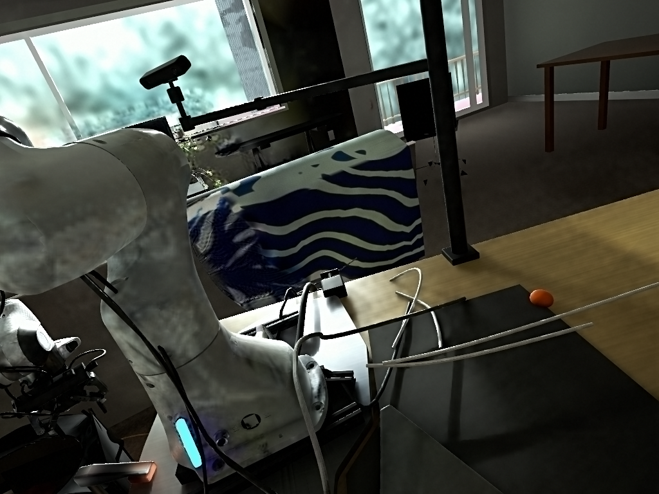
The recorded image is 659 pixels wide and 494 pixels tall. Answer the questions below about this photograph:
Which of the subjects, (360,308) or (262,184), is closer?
(360,308)

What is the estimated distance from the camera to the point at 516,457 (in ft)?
1.398

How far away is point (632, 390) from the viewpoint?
1.510ft

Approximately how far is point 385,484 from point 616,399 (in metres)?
0.292

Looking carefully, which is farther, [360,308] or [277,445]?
[360,308]

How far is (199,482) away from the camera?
0.491 meters

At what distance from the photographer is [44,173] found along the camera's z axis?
12.04 inches

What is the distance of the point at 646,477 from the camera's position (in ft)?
1.238

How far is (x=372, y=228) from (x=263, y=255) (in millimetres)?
486

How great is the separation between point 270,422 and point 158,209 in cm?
28.7

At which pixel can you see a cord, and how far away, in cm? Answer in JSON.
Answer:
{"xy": [395, 319], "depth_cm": 61.3}

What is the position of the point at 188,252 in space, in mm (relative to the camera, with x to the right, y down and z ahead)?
(-159, 6, 435)

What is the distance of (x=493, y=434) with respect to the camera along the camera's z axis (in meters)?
0.456

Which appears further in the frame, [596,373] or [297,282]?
[297,282]

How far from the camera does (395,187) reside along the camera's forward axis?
1635mm

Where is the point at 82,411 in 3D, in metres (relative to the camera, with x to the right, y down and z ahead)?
(-0.607, 0.406, 0.944)

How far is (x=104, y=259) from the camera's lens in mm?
355

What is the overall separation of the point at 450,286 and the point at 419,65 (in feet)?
1.343
